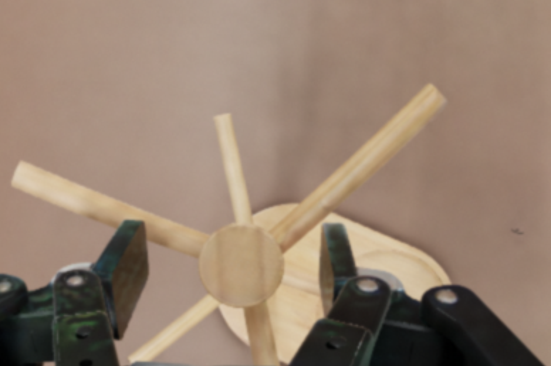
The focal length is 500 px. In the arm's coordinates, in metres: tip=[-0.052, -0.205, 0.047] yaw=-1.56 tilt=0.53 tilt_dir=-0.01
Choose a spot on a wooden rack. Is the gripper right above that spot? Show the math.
Wooden rack: at (271, 307)
Spot straight below the gripper: (237, 249)
Gap right in the image: about 0.018 m
Gap up in the image: about -0.041 m
Image right, in the arm's axes = (cos(yaw), sin(yaw)) = (cos(-1.56), sin(-1.56)) = (0.011, -1.000)
Image up, in the arm's axes = (-sin(yaw), cos(yaw)) = (1.000, 0.011)
Move = gap right * image right + gap up * image up = 0.018 * (0.011, -1.000) + (-0.041) * (1.000, 0.011) = (-0.041, -0.018) m
New position = tip + move = (-0.052, -0.205) + (-0.041, -0.018) = (-0.093, -0.223) m
Length of the move = sqrt((-0.041)^2 + (-0.018)^2) = 0.045 m
Lined up (within 0.02 m)? 0.045 >= 0.02, so no
